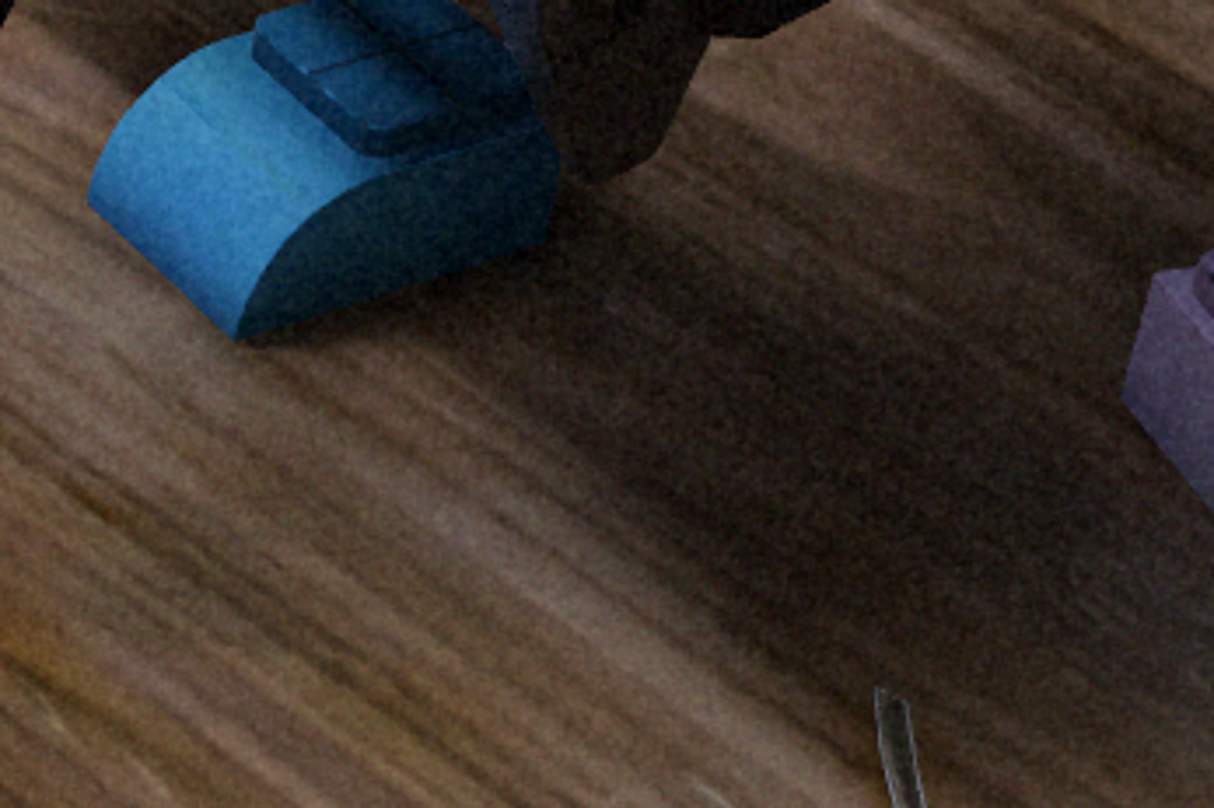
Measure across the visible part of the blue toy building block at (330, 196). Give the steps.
Real size ≈ 3.7 cm
Opposite edges: (272, 14), (363, 300)
Size in pixels = sqrt((363 - 272)^2 + (300 - 14)^2) = 300 px
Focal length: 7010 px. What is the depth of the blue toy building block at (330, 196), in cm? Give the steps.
Depth = focal length * real size / size in pixels = 7010 * 3.7 / 300 = 86.5 cm
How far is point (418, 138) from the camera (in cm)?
83.9
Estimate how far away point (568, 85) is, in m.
0.803
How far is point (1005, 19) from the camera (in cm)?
91.5
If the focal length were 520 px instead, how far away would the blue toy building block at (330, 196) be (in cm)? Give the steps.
Depth = focal length * real size / size in pixels = 520 * 3.7 / 300 = 6.4 cm
